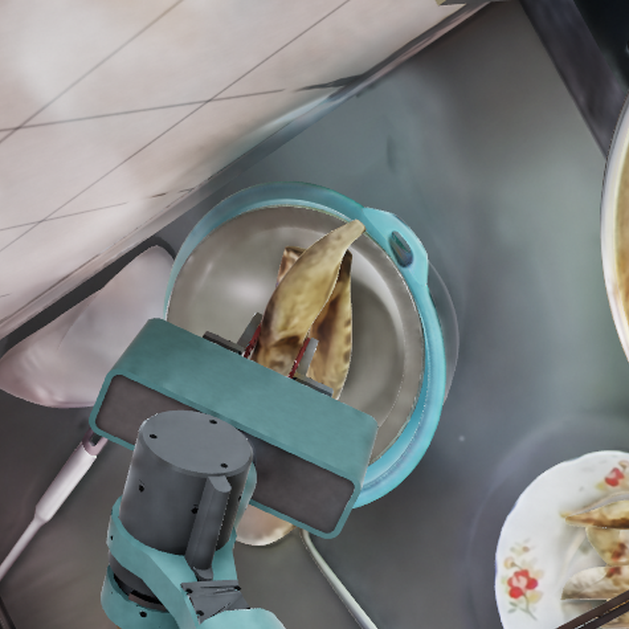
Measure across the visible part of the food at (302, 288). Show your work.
True size ~ 3.3 cm
Endpoints: (282, 278), (326, 301)
Apparent size = sqrt((326 - 282)**2 + (301 - 278)**2) = 50 px
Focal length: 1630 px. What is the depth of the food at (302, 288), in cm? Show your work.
Distance from the camera = focal length * true size / apparent size = 1630 * 3.3 / 50 = 107.6 cm
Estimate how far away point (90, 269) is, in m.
1.254
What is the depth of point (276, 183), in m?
1.053
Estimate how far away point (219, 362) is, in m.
0.944
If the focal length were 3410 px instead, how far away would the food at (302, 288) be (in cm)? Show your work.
Distance from the camera = focal length * true size / apparent size = 3410 * 3.3 / 50 = 225.1 cm
